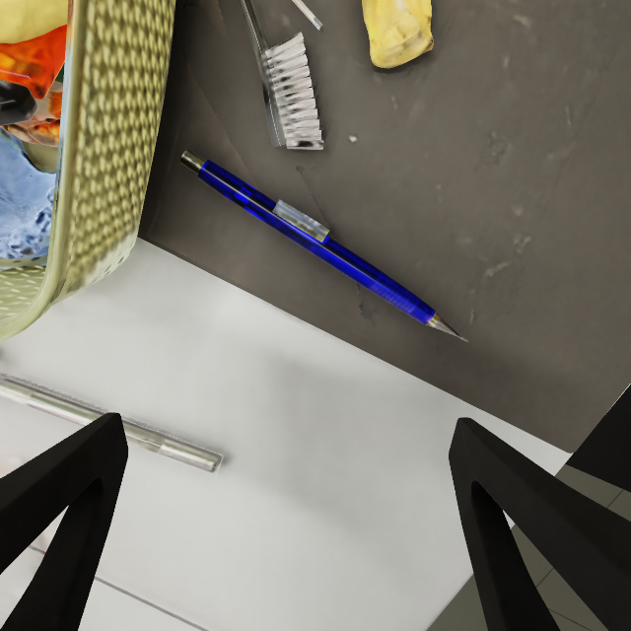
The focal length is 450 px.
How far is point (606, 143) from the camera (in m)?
0.176
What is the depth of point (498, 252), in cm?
19.0
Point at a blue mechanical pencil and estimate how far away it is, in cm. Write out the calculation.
Location: (313, 243)
Edge pixels: (183, 153), (449, 324)
Apparent size = sqrt((449 - 183)^2 + (324 - 153)^2) = 316 px
Physical size: about 13.1 cm
Distance = focal length * physical size / apparent size = 450 * 13.1 / 316 = 18.7 cm
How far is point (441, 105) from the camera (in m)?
0.177
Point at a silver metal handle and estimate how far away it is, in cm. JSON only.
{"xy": [141, 440], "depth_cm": 21.8}
